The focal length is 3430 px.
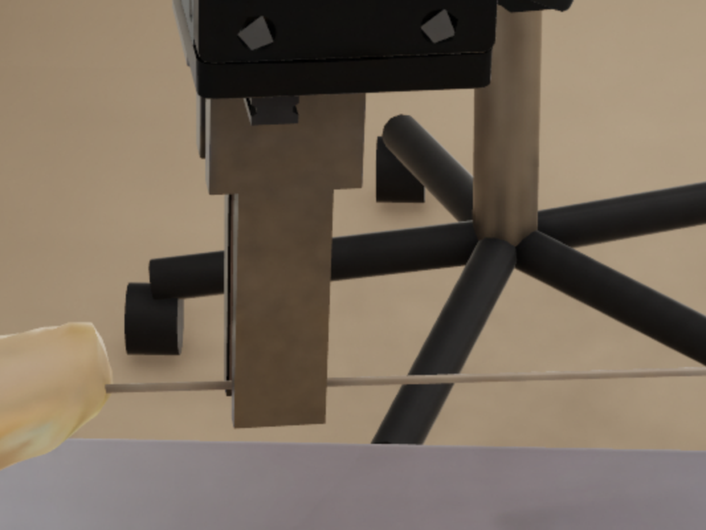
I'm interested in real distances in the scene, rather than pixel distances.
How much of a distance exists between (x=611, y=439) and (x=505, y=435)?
0.230 feet

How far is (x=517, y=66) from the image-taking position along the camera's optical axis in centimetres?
223.9

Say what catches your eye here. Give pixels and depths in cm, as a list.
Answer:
- chair [504,123]: 225.8 cm
- loaded skewer [65,388]: 58.9 cm

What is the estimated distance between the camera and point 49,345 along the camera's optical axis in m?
0.601

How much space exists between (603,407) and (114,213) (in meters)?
0.446

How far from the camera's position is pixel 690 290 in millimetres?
2443

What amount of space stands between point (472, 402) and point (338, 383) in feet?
5.603

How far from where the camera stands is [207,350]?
2.373 meters

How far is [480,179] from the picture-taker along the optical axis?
2.288 metres

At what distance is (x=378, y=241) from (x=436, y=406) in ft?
0.595

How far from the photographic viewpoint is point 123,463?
760 mm

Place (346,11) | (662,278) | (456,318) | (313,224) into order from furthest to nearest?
(662,278) → (456,318) → (313,224) → (346,11)

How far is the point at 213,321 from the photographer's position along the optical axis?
240.9 centimetres

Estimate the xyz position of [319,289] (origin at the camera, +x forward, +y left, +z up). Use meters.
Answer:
(0.587, 0.006, -0.004)

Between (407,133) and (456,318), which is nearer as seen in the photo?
(456,318)

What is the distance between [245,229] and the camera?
57.9 cm

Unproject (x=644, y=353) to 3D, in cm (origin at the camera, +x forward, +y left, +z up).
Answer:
(236.6, -20.1, -6.1)

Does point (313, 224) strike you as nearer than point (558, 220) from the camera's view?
Yes
